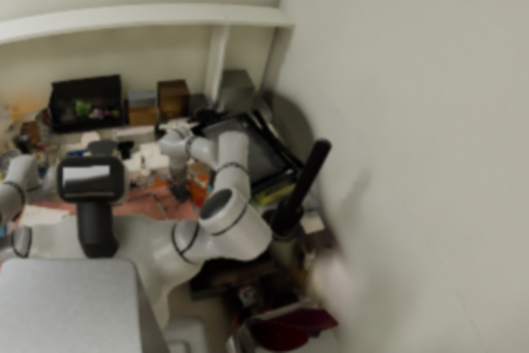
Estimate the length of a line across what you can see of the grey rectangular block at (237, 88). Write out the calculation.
Actual size: about 20.0 cm
Edges: (234, 110), (240, 69)
Size in the image = sqrt((240 - 234)^2 + (110 - 69)^2) = 41 px
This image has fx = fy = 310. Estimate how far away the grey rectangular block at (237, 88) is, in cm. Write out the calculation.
Distance = focal length * actual size / size in the image = 310 * 20.0 / 41 = 151.2 cm
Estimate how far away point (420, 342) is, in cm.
73.0
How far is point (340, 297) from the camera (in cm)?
111.7
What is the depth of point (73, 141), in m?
1.181
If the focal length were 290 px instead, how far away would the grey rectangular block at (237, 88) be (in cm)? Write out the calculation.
Distance = focal length * actual size / size in the image = 290 * 20.0 / 41 = 141.5 cm
